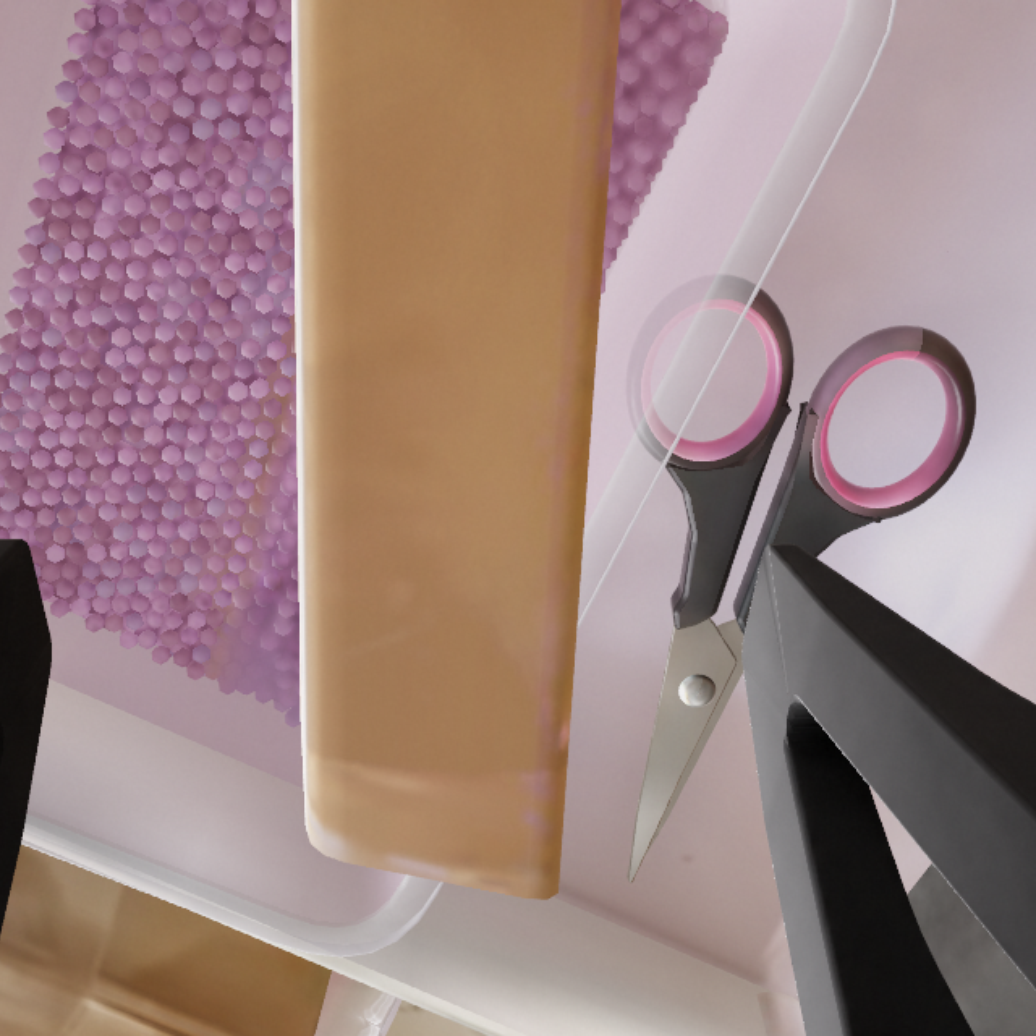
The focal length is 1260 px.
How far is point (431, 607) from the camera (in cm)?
14.8
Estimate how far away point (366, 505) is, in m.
0.144
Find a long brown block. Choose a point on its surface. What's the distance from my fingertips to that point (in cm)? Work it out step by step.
Where the fingertips would meet: pixel (404, 592), depth ≈ 11.7 cm
Long brown block: pixel (415, 178), depth ≈ 13.2 cm
Ahead = object depth - fingertip depth = 13.2 - 11.7 = 1.5 cm
Right of the fingertips ≈ 0.0 cm
Down from the fingertips ≈ -4.2 cm
Total distance = √(ahead² + right² + down²) = √(1.5² + 0.0² + (-4.2)²) = 4.5 cm
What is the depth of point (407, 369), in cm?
13.9
